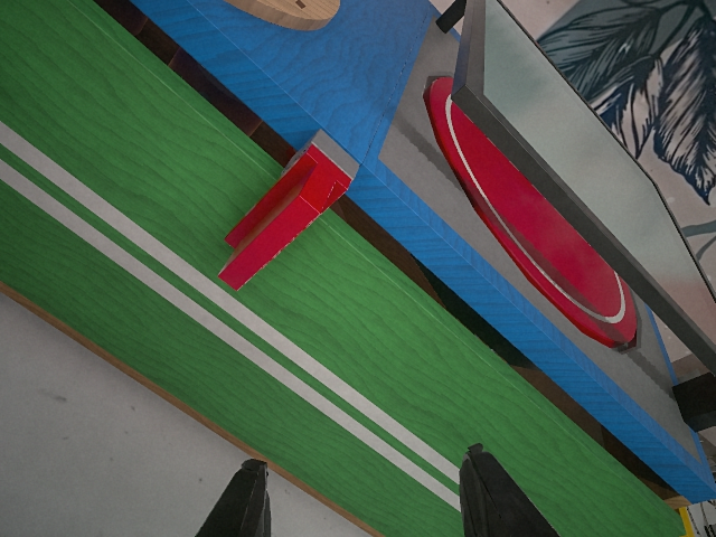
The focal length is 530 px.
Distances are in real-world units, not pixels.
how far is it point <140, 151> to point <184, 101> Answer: Measured in 3D, the distance from point <140, 151> to point <184, 101> is 0.9 inches.
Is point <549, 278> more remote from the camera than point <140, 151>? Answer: yes
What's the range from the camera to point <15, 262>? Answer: The distance from the camera to point <15, 262> comes out to 7.8 inches.
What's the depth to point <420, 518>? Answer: The z-distance from the camera to point <420, 518> is 9.9 inches.
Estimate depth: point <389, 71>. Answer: Looking through the camera, point <389, 71> is about 8.6 inches away.
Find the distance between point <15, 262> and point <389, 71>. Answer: The Euclidean distance from point <15, 262> to point <389, 71> measures 6.5 inches.
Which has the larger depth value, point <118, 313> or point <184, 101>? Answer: Of point <118, 313> and point <184, 101>, the more remote from the camera is point <118, 313>.
